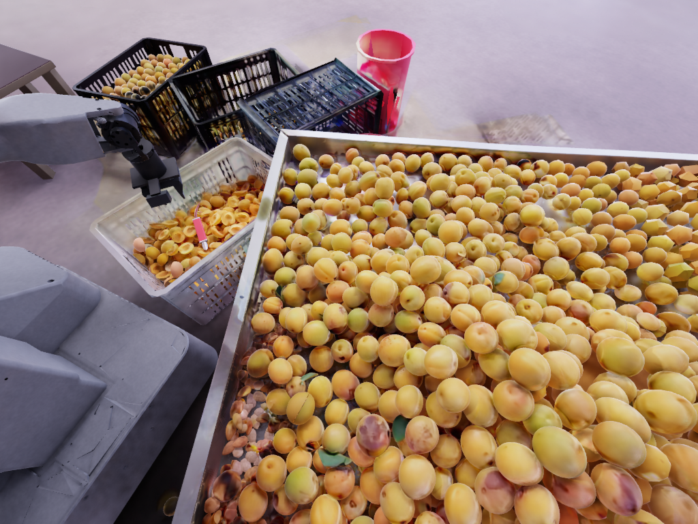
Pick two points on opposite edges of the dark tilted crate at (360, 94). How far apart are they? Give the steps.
Physical size ≈ 52.6 cm
Opposite edges: (242, 121), (380, 90)
Apparent size = √((380 - 242)² + (121 - 90)²) = 141 px
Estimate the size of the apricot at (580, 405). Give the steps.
Physical size ≈ 4.2 cm
Opposite edges: (560, 417), (592, 399)
Apparent size = √((592 - 560)² + (417 - 399)²) = 37 px
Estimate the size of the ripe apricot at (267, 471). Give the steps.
Physical size ≈ 4.3 cm
Opposite edges: (257, 468), (285, 478)
Apparent size = √((285 - 257)² + (478 - 468)²) = 30 px
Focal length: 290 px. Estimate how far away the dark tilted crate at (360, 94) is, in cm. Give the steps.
Distance = focal length × physical size / apparent size = 290 × 52.6 / 141 = 108.2 cm
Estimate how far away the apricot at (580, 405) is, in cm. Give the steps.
Distance = focal length × physical size / apparent size = 290 × 4.2 / 37 = 32.9 cm
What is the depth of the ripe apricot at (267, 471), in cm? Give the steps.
Distance = focal length × physical size / apparent size = 290 × 4.3 / 30 = 41.6 cm
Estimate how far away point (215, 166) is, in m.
1.015
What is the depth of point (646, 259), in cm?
61.1
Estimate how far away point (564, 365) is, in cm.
35.0
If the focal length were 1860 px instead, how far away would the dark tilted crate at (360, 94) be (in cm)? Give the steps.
Distance = focal length × physical size / apparent size = 1860 × 52.6 / 141 = 693.9 cm
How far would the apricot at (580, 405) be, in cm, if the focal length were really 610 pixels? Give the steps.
Distance = focal length × physical size / apparent size = 610 × 4.2 / 37 = 69.2 cm
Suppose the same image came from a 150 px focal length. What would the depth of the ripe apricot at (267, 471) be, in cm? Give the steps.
Distance = focal length × physical size / apparent size = 150 × 4.3 / 30 = 21.5 cm
